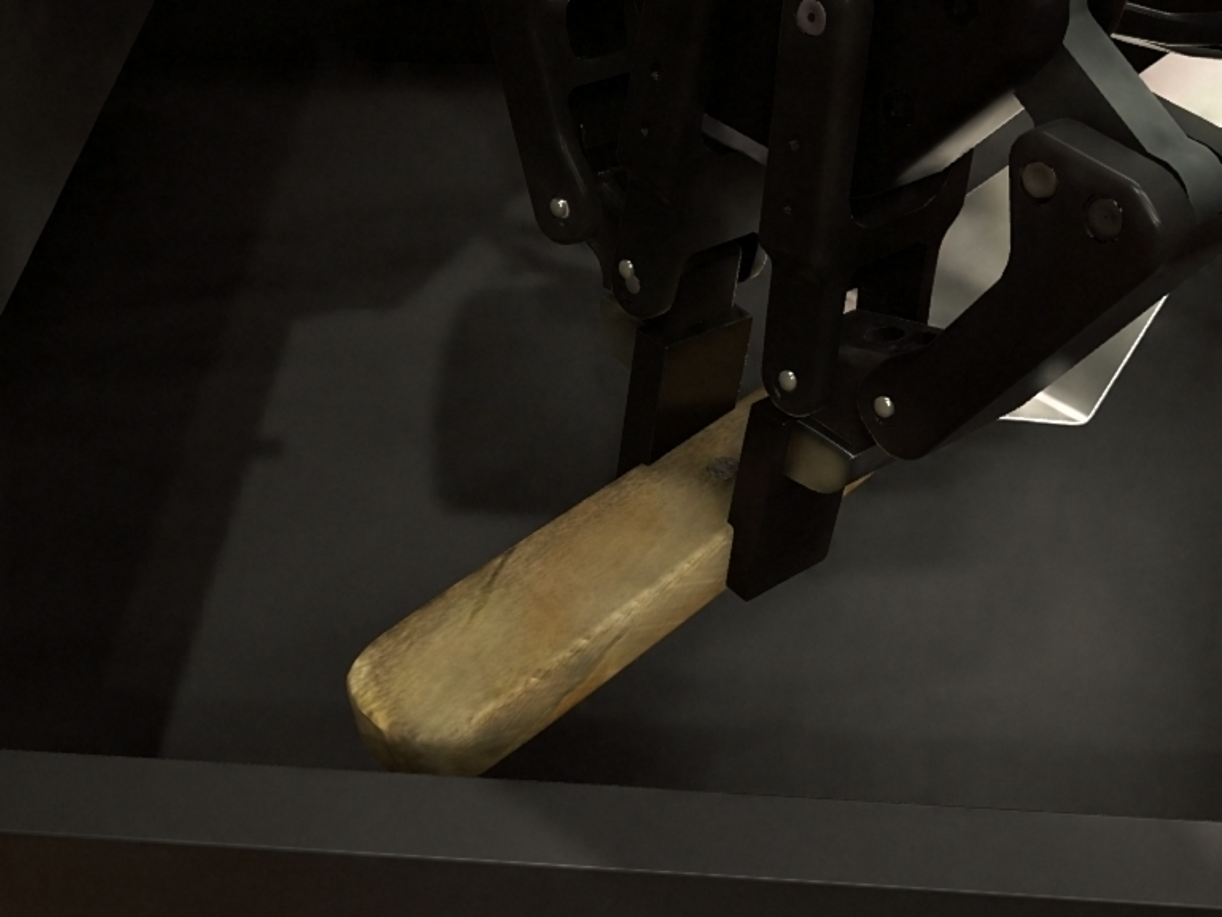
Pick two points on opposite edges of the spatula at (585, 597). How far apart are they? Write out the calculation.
Physical size ≈ 2.7 cm
Edges: (539, 529), (630, 662)
Size in the image = √((630 - 539)² + (662 - 529)²) = 161 px
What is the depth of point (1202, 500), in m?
0.33
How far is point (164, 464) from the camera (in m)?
0.35
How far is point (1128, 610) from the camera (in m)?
0.31
